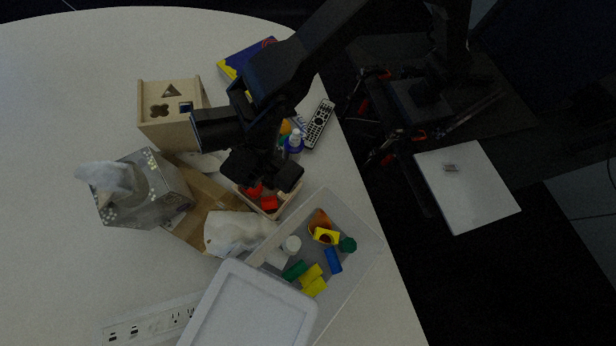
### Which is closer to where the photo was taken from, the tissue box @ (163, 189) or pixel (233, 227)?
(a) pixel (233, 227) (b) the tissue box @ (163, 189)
b

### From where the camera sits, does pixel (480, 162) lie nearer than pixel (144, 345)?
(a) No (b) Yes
a

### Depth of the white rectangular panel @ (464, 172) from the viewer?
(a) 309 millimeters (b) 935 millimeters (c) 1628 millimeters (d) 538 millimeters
d

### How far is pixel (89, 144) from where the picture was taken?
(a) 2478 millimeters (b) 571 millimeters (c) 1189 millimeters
b

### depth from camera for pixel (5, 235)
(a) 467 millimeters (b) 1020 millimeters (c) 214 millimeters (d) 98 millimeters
a

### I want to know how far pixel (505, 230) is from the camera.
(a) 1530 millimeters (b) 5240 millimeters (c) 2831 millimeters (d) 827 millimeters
a

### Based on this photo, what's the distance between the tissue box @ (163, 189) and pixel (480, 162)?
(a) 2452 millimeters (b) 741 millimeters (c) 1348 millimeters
b

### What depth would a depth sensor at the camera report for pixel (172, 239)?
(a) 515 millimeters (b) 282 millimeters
a

